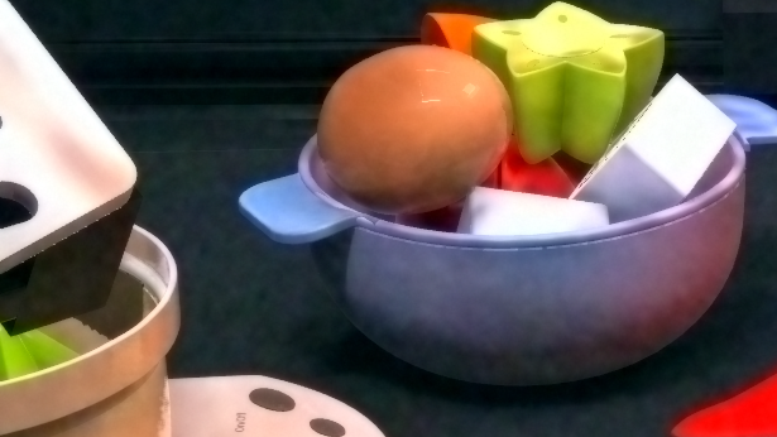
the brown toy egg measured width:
51 mm
